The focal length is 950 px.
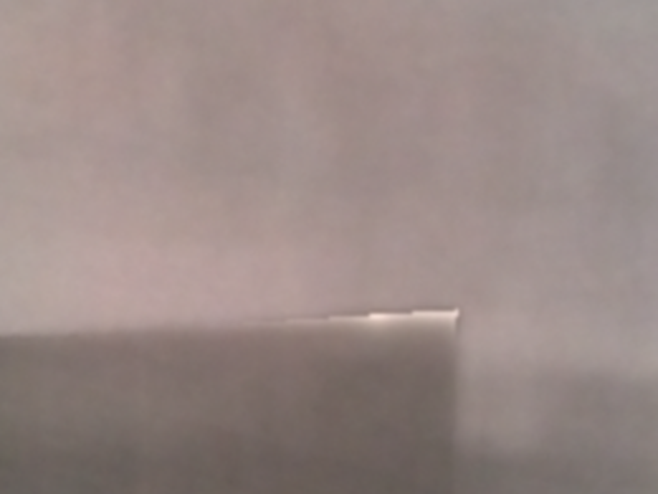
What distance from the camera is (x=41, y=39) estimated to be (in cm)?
10.0

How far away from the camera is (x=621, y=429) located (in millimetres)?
130

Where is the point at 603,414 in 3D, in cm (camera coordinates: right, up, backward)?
(3.4, -2.1, -12.9)

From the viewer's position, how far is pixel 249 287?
11.6 cm

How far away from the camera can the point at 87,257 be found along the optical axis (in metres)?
0.11

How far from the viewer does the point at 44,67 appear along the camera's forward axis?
0.10 meters

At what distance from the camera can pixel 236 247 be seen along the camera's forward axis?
113 mm

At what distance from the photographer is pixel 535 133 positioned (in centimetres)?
11.2

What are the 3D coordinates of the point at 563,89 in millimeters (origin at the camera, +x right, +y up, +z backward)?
(26, 18, -110)

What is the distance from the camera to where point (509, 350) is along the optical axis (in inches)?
4.86

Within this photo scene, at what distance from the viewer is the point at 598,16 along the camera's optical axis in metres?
0.11
